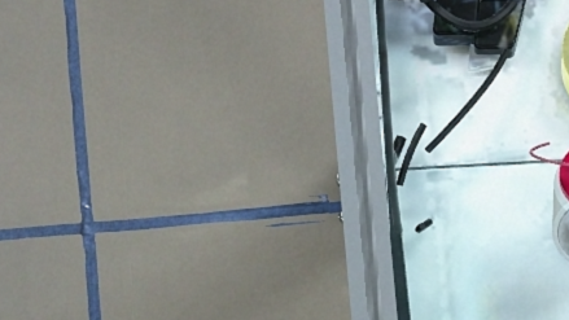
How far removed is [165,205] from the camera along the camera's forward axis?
435.7 centimetres

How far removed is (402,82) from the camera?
14.666 ft

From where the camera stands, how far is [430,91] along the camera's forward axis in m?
4.467

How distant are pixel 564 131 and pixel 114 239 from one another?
0.402m

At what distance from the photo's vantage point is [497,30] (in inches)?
175.19

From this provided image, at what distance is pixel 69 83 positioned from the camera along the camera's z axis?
439.4 centimetres

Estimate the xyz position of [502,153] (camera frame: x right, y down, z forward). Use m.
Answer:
(0.185, -0.005, 4.447)

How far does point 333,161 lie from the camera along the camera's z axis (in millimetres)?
4364

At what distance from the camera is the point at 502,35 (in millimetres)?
4448

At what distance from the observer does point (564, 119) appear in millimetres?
4454

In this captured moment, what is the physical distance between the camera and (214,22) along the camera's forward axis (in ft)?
14.457

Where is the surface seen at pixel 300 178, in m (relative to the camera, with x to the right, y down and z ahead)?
(0.013, 0.015, 4.360)

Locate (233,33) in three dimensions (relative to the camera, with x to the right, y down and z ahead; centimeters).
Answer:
(-4.2, -10.7, 440.3)
